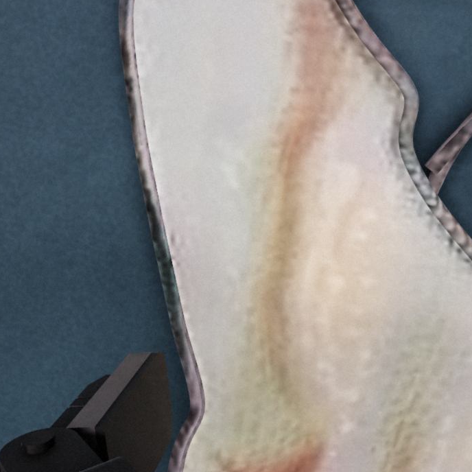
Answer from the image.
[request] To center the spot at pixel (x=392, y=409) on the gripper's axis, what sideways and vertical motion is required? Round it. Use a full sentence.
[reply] The end effector points straight at the spot at pixel (x=392, y=409) after shifting 1cm right and 5cm down.
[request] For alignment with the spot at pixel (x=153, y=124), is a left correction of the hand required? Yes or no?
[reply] Yes
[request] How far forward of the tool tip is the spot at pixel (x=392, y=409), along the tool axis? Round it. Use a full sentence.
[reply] Counting only the direction the gripper points, the spot at pixel (x=392, y=409) is ahead of the jaw tips by 7cm.
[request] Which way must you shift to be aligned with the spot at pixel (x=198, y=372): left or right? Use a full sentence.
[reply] Horizontally, the spot at pixel (x=198, y=372) is offset from the gripper to the left.
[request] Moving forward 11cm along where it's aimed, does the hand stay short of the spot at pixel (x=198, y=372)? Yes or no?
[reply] No
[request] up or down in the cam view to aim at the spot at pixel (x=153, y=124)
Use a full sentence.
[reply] For the jaws to point directly at the spot at pixel (x=153, y=124), the camera frame direction is up.
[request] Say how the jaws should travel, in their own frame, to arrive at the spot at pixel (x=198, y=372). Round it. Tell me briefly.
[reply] Move 5cm left, 3cm down and 6cm forward.
